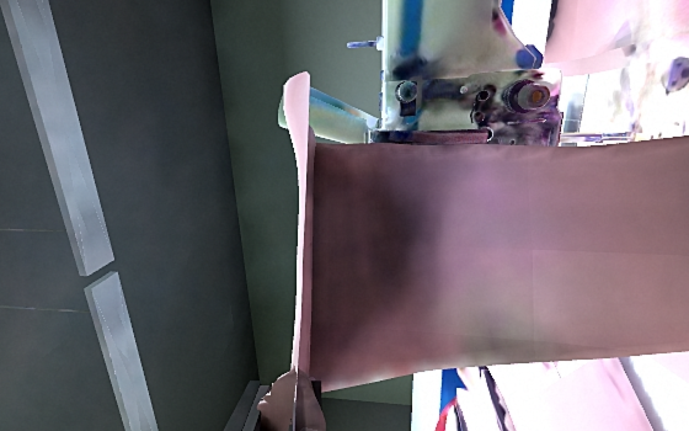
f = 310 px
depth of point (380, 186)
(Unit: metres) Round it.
0.21 m
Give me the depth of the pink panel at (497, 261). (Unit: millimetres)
196 mm
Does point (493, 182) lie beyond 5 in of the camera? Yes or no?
Yes
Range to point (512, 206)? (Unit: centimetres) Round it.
20 cm
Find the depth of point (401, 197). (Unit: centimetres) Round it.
21 cm
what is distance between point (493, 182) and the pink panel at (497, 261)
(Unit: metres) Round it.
0.05 m
